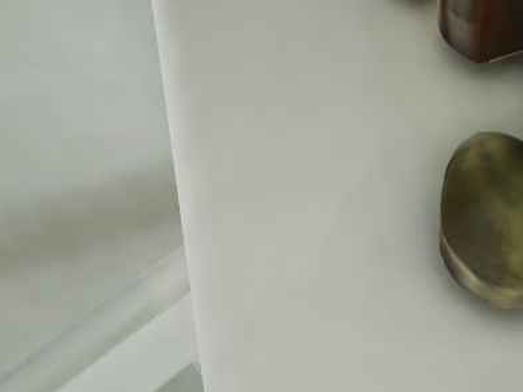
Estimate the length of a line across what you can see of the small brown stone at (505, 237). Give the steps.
Physical span ≈ 3.8 cm
Edge pixels: (505, 132), (505, 308)
Span in the image = 308 - 132 = 176 px
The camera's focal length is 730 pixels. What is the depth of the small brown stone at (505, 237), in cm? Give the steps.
Distance from the camera = focal length · physical span / span in the image = 730 · 3.8 / 176 = 15.8 cm
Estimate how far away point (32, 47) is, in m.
0.326
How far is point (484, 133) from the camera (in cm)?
16.2
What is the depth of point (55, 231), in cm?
42.8
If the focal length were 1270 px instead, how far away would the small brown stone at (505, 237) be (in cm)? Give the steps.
Distance from the camera = focal length · physical span / span in the image = 1270 · 3.8 / 176 = 27.4 cm
